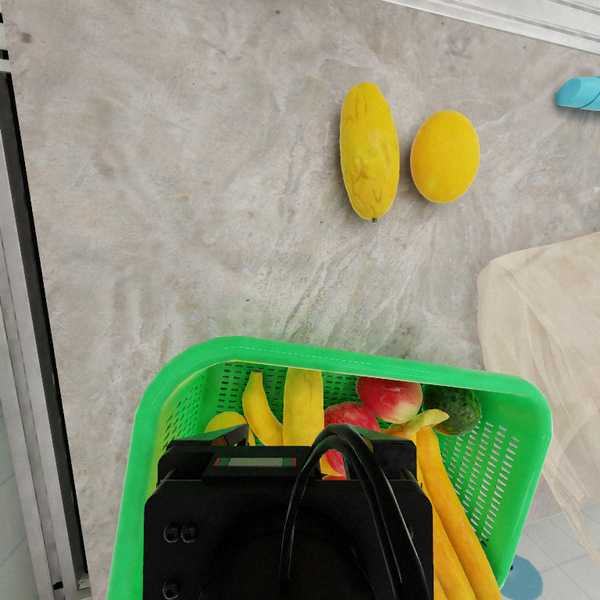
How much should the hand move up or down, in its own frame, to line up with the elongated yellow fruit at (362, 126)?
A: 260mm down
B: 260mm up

B

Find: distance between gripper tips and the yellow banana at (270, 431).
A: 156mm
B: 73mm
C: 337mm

B

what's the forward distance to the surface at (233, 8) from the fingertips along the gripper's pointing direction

25mm

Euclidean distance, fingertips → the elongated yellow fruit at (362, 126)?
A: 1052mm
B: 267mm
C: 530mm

B

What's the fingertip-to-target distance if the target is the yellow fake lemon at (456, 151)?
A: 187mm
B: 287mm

B

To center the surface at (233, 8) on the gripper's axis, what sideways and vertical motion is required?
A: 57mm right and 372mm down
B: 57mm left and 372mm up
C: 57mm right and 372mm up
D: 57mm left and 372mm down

B

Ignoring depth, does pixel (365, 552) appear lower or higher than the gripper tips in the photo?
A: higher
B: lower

B

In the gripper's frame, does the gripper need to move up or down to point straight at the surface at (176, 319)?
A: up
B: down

A

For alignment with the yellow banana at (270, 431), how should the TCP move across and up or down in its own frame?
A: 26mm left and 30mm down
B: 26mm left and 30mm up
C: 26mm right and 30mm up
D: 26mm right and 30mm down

A

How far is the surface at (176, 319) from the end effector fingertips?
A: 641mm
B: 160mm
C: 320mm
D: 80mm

B

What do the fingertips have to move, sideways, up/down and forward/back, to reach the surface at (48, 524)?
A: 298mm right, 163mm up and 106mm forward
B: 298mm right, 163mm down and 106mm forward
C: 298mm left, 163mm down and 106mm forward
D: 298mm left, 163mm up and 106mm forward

C

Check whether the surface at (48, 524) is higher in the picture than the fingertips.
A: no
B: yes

A

